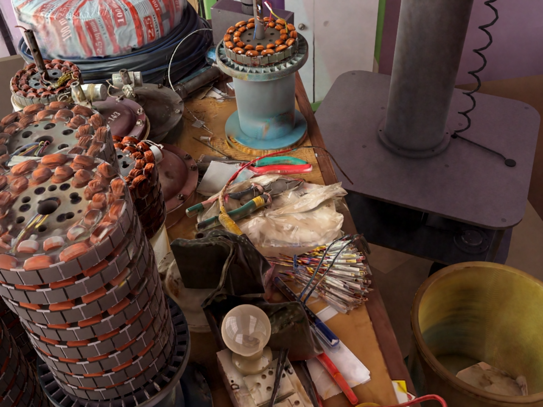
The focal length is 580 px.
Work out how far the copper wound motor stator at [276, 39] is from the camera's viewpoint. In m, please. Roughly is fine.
0.95
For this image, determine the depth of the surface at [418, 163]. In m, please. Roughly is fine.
1.50
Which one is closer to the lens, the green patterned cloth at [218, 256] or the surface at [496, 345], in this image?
green patterned cloth at [218, 256]
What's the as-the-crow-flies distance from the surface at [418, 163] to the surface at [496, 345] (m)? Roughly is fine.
0.54
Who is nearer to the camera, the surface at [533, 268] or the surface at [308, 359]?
surface at [308, 359]
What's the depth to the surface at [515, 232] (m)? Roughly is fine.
1.87
